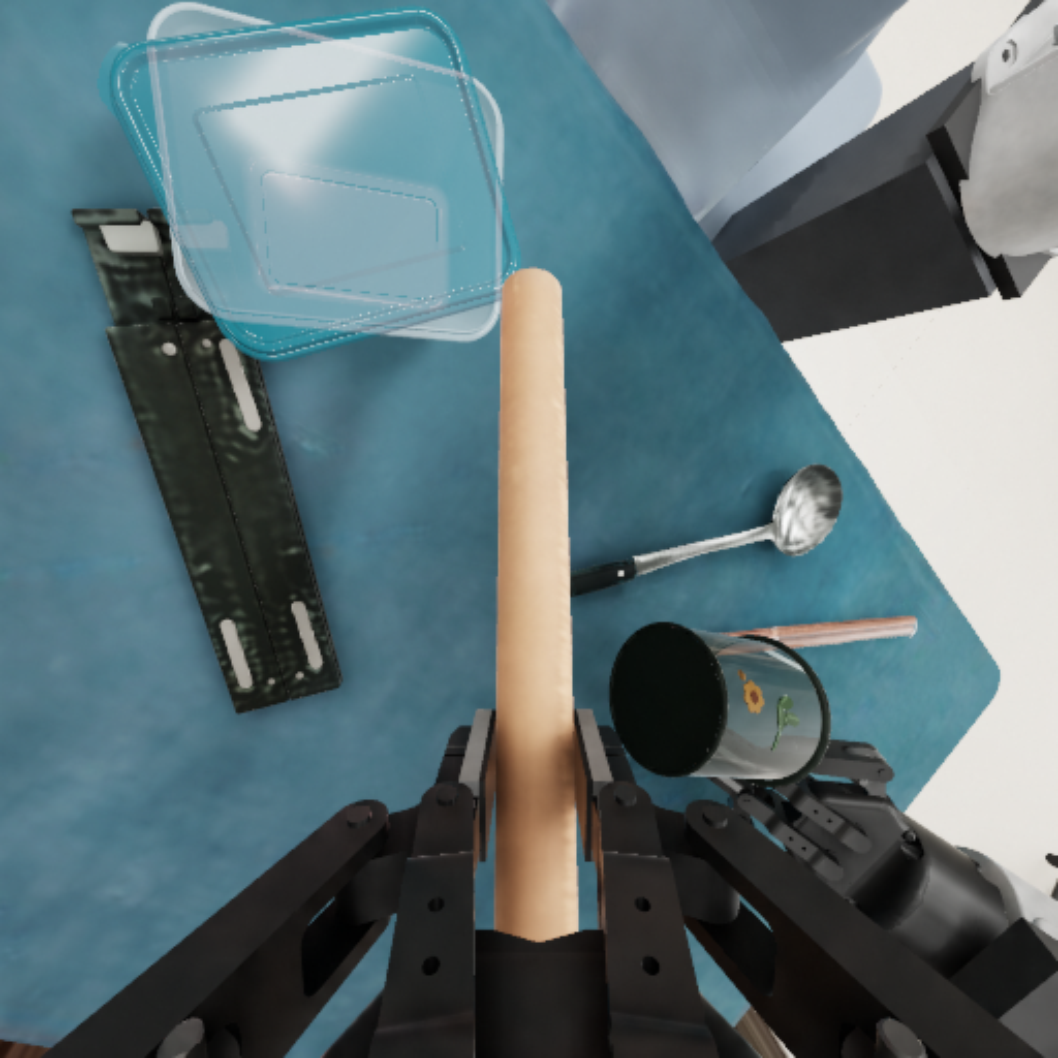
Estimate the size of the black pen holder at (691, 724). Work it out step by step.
Physical span ≈ 13.0 cm
Edge pixels: (609, 693), (830, 716)
Span in pixels = √((830 - 609)² + (716 - 693)²) = 222 px
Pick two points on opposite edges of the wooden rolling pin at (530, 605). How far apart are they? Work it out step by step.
Physical span ≈ 2.3 cm
Edge pixels: (498, 605), (569, 605)
Span in pixels = 569 - 498 = 71 px
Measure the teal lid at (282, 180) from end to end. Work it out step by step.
Physical span ≈ 13.9 cm
Edge pixels: (163, 213), (485, 124)
Span in pixels = √((485 - 163)² + (213 - 124)²) = 334 px
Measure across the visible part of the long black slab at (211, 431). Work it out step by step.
Physical span ≈ 27.4 cm
Edge pixels: (135, 208), (302, 697)
Span in pixels = √((302 - 135)² + (697 - 208)²) = 517 px
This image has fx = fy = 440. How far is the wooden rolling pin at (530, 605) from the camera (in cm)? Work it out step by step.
Distance from the camera = focal length × physical span / span in pixels = 440 × 2.3 / 71 = 14.3 cm
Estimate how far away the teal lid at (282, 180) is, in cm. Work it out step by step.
Distance from the camera = focal length × physical span / span in pixels = 440 × 13.9 / 334 = 18.3 cm
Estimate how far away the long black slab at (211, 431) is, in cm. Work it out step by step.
Distance from the camera = focal length × physical span / span in pixels = 440 × 27.4 / 517 = 23.3 cm
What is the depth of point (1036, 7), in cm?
33.1
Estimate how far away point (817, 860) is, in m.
0.28
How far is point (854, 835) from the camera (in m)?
0.27
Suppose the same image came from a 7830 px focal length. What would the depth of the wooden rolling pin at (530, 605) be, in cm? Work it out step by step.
Distance from the camera = focal length × physical span / span in pixels = 7830 × 2.3 / 71 = 253.6 cm
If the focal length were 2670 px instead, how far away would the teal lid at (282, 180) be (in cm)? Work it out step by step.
Distance from the camera = focal length × physical span / span in pixels = 2670 × 13.9 / 334 = 111.1 cm
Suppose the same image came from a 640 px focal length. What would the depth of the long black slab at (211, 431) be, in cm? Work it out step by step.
Distance from the camera = focal length × physical span / span in pixels = 640 × 27.4 / 517 = 33.9 cm
